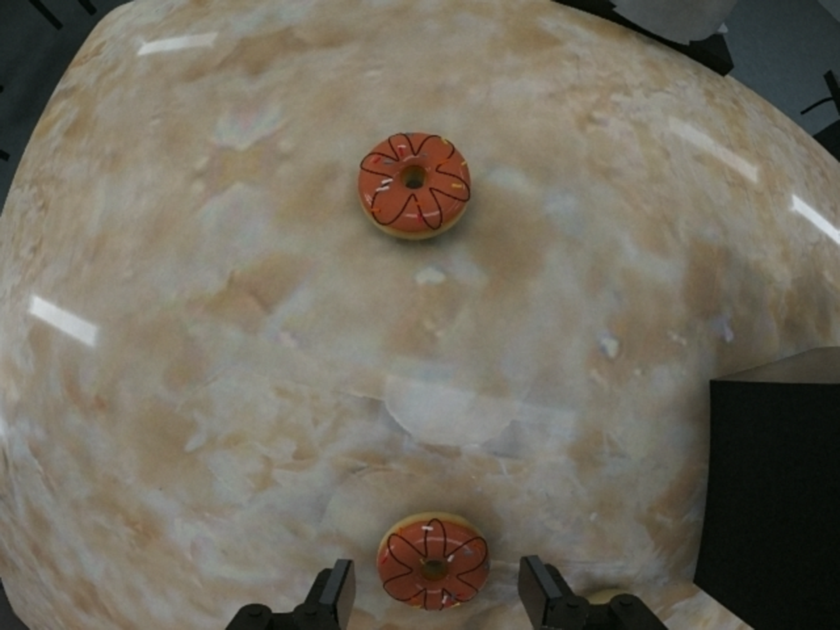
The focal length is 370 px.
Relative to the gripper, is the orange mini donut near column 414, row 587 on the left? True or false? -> true
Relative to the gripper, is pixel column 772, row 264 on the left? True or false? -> false
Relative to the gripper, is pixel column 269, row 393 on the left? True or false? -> true
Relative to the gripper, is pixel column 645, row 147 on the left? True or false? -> false
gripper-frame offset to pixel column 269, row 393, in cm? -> left 8.4 / up 8.0 / forward 2.9
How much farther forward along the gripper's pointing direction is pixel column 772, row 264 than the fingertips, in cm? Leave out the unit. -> 2.8
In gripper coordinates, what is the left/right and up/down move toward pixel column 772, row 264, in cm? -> right 24.9 / up 15.7
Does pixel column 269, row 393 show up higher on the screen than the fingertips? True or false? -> true
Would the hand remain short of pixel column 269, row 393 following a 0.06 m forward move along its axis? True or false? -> false
